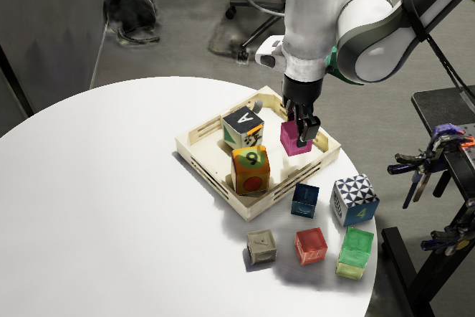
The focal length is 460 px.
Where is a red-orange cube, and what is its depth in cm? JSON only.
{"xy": [307, 248], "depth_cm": 97.0}
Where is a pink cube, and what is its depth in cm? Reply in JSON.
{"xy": [289, 146], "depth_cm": 98.1}
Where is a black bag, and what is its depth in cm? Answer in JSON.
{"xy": [122, 31], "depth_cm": 258.5}
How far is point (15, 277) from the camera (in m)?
0.973
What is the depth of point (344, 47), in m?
0.688
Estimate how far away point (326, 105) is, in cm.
236.3
